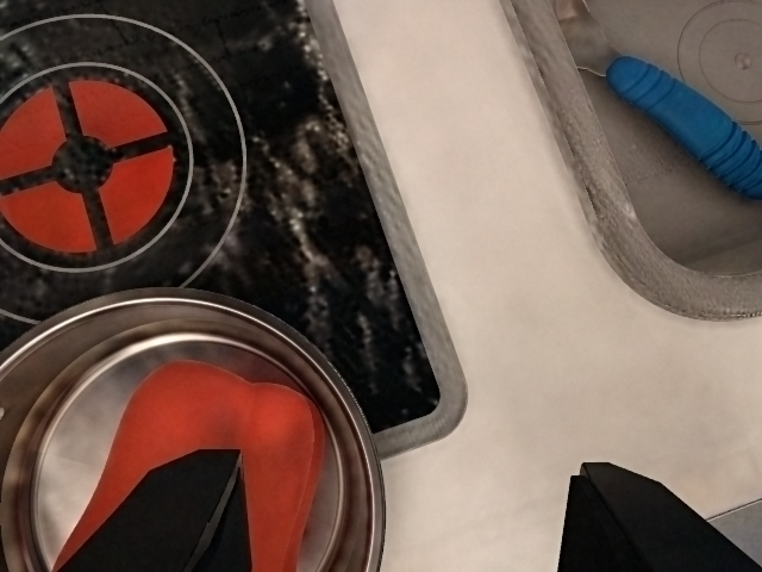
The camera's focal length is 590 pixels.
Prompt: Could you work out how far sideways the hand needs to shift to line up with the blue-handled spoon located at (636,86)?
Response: Right: 0.099 meters.

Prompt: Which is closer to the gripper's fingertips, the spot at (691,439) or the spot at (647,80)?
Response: The spot at (691,439).

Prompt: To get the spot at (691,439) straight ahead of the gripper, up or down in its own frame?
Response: Down.

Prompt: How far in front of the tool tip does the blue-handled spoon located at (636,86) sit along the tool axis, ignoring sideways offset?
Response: About 0.178 meters.

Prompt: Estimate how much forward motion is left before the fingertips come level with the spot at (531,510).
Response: About 0.053 meters.

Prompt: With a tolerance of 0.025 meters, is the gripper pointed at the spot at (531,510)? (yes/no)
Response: No.

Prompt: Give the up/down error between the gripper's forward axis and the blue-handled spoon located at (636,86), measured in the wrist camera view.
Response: Up: 0.053 meters.

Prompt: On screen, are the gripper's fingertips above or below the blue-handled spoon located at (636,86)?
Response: Below.

